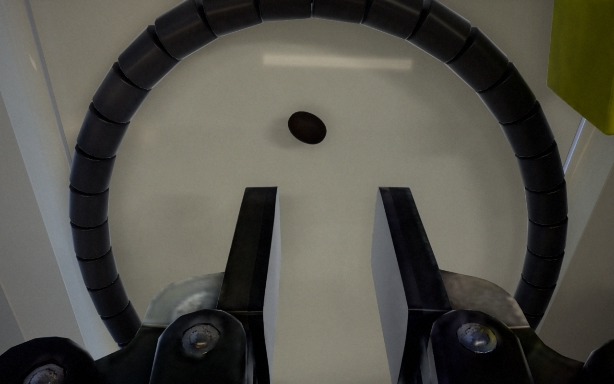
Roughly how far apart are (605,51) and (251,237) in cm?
7.5

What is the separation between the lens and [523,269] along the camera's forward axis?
144 mm

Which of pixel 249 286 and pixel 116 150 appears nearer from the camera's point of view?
pixel 249 286

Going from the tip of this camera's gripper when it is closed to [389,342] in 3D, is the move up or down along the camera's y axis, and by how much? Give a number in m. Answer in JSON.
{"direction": "down", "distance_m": 0.020}

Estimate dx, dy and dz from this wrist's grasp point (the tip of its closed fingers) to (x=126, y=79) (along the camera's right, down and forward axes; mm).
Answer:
(-46, -33, 1)

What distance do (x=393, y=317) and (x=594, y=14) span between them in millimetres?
70

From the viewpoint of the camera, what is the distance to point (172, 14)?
101mm

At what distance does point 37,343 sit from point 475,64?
0.098 m

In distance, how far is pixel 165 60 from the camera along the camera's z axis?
0.345 ft

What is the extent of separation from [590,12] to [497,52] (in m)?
0.019

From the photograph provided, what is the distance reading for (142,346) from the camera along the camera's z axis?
0.067m

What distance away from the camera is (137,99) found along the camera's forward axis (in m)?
0.111

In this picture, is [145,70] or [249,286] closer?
[249,286]

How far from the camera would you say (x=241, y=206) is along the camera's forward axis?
0.093 m

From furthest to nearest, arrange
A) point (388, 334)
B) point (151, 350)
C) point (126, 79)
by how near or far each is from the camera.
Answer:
point (126, 79) > point (388, 334) > point (151, 350)

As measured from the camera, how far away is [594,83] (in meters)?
0.094

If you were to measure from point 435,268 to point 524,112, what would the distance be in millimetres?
55

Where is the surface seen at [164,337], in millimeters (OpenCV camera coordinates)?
(-19, 19, 62)

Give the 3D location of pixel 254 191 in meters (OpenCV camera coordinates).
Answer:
(-0.011, 0.000, 0.097)

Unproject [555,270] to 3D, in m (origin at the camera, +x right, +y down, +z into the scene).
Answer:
(0.073, 0.023, 0.137)

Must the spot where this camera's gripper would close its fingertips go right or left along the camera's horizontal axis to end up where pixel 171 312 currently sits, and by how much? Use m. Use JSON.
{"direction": "left", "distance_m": 0.025}

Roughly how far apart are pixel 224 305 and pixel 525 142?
8.5 centimetres

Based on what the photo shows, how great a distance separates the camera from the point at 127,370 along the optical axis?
0.064m

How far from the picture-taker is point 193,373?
0.188 feet

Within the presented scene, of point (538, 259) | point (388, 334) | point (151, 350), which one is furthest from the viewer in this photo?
point (538, 259)

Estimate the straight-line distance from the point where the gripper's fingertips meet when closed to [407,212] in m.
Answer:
0.022

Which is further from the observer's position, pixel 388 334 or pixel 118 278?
pixel 118 278
